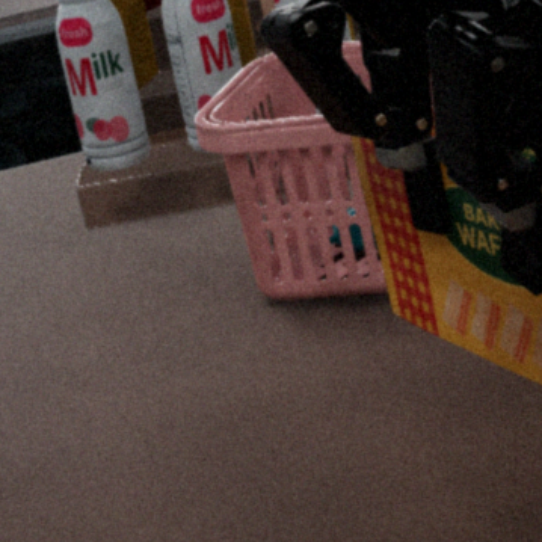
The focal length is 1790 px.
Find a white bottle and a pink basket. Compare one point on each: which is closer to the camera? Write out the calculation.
White bottle: at (94, 41), depth: about 157.5 cm
Pink basket: at (224, 115), depth: about 135.4 cm
Depths: 135.4 < 157.5
Closer: pink basket
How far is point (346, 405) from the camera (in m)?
1.186
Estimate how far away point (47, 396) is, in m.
1.296
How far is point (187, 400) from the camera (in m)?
1.242
